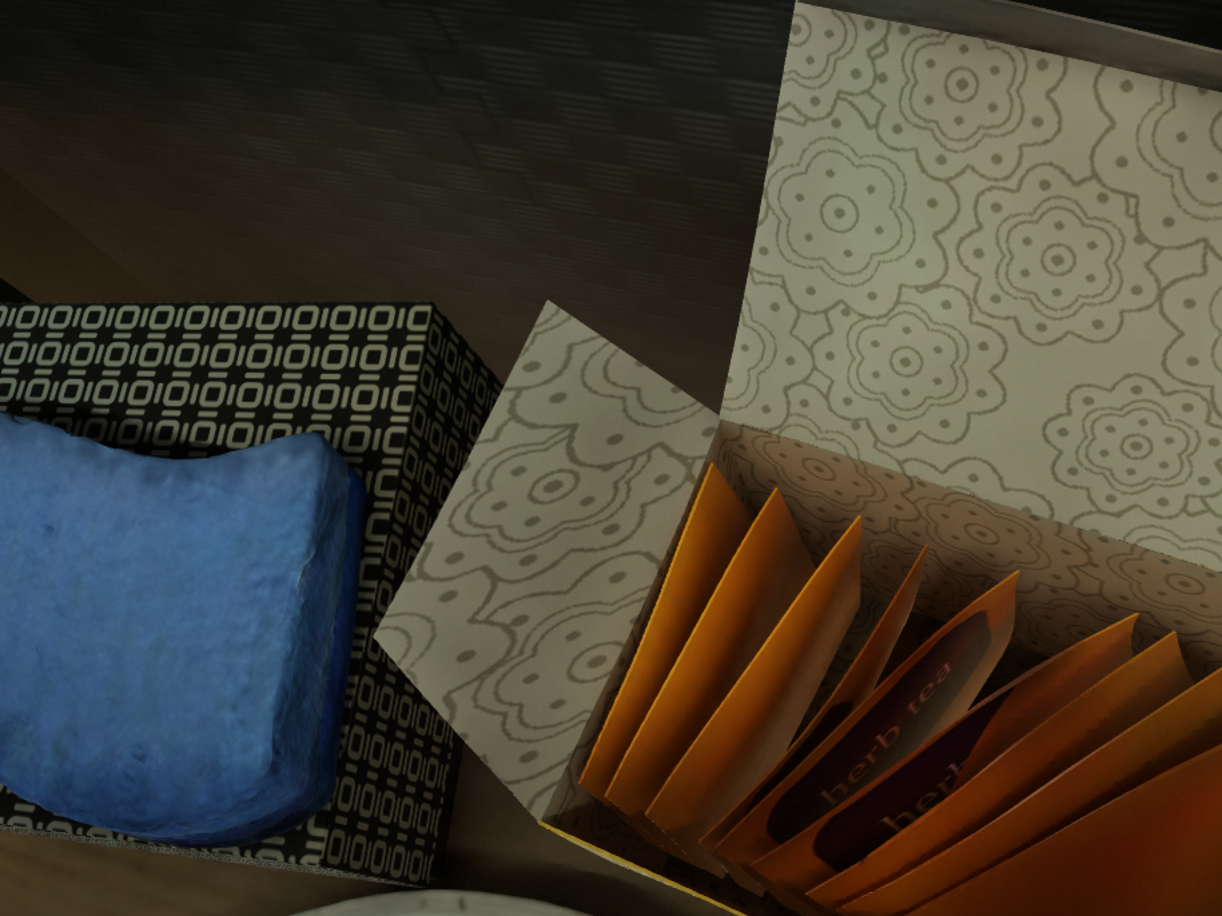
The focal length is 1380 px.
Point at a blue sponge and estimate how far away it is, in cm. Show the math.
Position in the image: (60, 661)
Endpoints: (39, 804), (72, 434)
Size in the image = √((72 − 39)² + (804 − 434)²) = 371 px
Real size ≈ 6.5 cm
Depth = focal length × real size / size in the image = 1380 × 6.5 / 371 = 24.2 cm
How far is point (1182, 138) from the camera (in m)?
0.186
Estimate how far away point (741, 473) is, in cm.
24.8
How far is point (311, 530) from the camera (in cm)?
23.4
